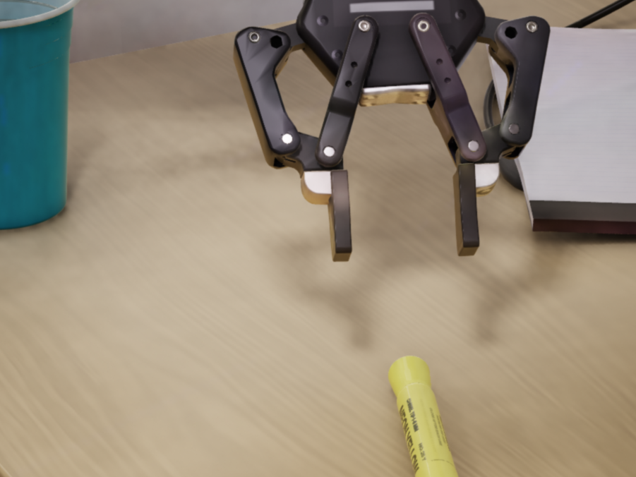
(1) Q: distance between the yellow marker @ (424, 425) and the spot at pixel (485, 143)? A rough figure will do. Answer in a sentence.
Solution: The distance of the yellow marker @ (424, 425) from the spot at pixel (485, 143) is about 13 centimetres.
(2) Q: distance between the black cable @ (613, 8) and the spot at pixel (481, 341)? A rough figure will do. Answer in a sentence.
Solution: The distance of the black cable @ (613, 8) from the spot at pixel (481, 341) is about 43 centimetres.
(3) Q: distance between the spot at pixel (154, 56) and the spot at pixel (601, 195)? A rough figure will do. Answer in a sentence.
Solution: The distance of the spot at pixel (154, 56) from the spot at pixel (601, 195) is about 36 centimetres.
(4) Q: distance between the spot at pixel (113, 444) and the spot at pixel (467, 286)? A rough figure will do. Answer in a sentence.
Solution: The distance of the spot at pixel (113, 444) from the spot at pixel (467, 286) is about 22 centimetres.
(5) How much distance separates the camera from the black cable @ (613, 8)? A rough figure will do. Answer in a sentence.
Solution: The camera is separated from the black cable @ (613, 8) by 157 centimetres.
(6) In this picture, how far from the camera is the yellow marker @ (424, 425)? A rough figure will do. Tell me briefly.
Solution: The yellow marker @ (424, 425) is at a depth of 108 centimetres.
